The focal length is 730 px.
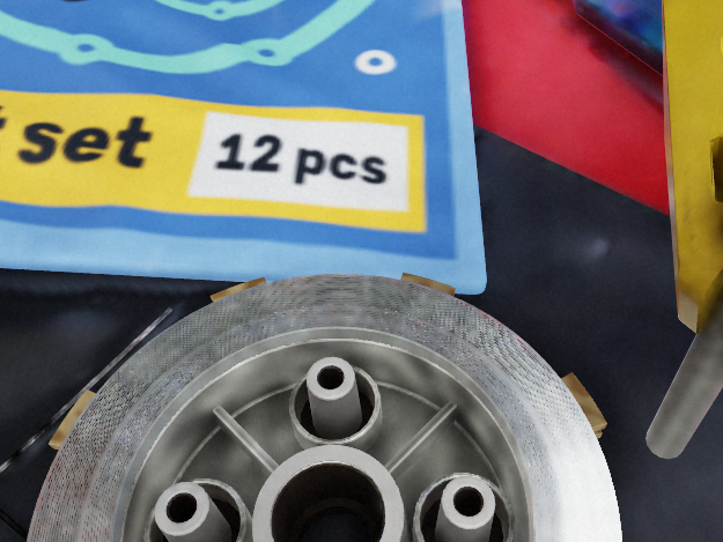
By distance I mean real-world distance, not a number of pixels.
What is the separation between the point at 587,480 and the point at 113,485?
0.088 metres

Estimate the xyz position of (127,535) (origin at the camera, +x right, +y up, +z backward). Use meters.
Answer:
(-0.044, -0.050, -0.141)

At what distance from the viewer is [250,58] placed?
0.259 m

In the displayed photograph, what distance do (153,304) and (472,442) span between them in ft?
0.319

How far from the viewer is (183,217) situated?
0.706 ft

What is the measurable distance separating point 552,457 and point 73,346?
128mm

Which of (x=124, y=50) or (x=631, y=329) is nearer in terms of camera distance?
(x=631, y=329)

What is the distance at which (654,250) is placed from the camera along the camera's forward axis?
0.681 ft

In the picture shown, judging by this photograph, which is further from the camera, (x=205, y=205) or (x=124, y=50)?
(x=124, y=50)

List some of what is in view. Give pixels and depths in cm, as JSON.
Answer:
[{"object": "blue handled screwdriver", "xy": [610, 9], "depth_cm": 25.9}]

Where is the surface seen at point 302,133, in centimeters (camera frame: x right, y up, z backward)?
(-1.9, 4.4, -23.5)

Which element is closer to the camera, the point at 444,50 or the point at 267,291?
the point at 267,291

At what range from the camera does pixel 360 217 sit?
0.213 meters

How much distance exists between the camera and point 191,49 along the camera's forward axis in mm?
267

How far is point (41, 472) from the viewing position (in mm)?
177

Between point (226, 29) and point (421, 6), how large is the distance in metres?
0.074

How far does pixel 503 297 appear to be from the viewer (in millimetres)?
200

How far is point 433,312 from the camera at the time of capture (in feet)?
0.526
